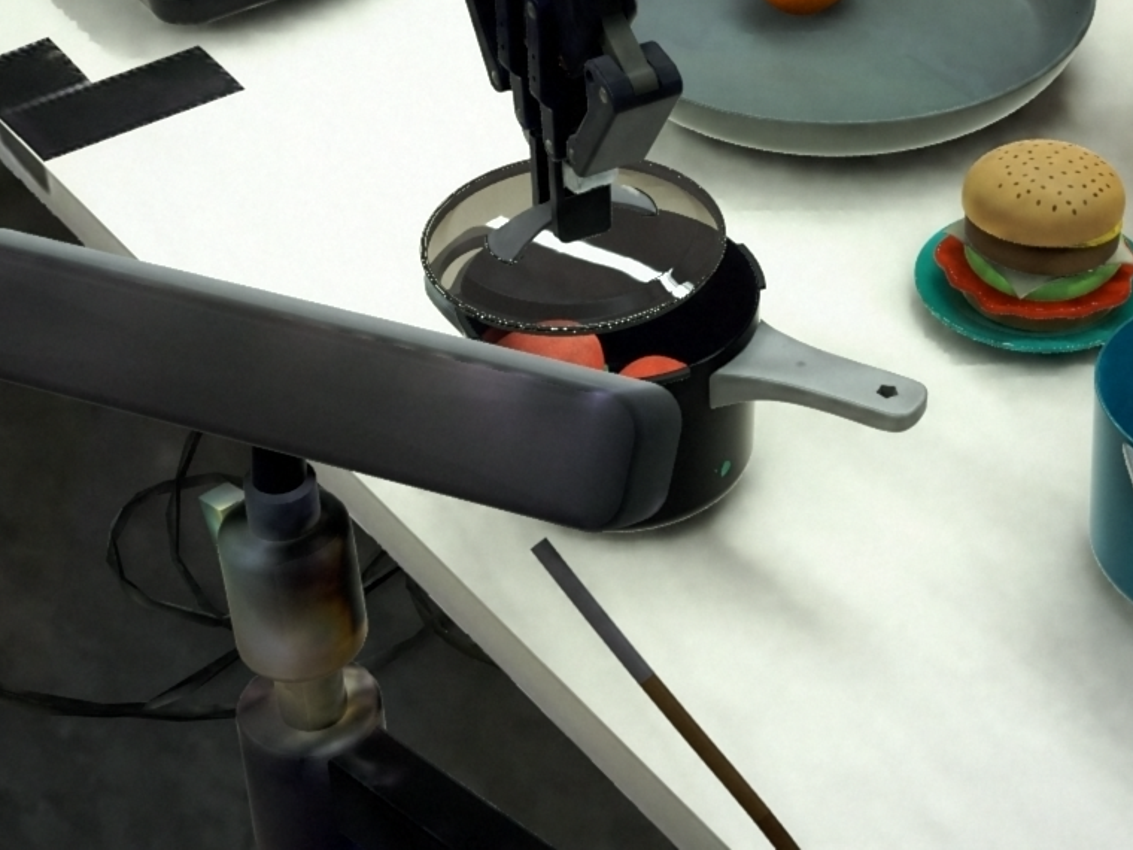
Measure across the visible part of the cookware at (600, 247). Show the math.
True size: about 11.2 cm
Edges: (418, 246), (724, 249)
Apparent size = sqrt((724 - 418)^2 + (249 - 246)^2) = 306 px
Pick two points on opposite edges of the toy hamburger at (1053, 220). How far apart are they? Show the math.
True size: about 7.9 cm
Edges: (1010, 326), (1084, 147)
Apparent size = sqrt((1084 - 1010)^2 + (326 - 147)^2) = 194 px
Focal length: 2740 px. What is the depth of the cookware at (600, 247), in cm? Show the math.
Distance from the camera = focal length * true size / apparent size = 2740 * 11.2 / 306 = 100.3 cm
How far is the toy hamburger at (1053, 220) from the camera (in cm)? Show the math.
Distance from the camera = focal length * true size / apparent size = 2740 * 7.9 / 194 = 111.6 cm
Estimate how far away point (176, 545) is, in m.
2.170
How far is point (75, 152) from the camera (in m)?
1.272
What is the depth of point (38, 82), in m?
1.322
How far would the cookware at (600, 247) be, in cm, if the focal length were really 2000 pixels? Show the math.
Distance from the camera = focal length * true size / apparent size = 2000 * 11.2 / 306 = 73.2 cm
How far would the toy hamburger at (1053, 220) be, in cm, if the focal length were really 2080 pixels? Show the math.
Distance from the camera = focal length * true size / apparent size = 2080 * 7.9 / 194 = 84.7 cm
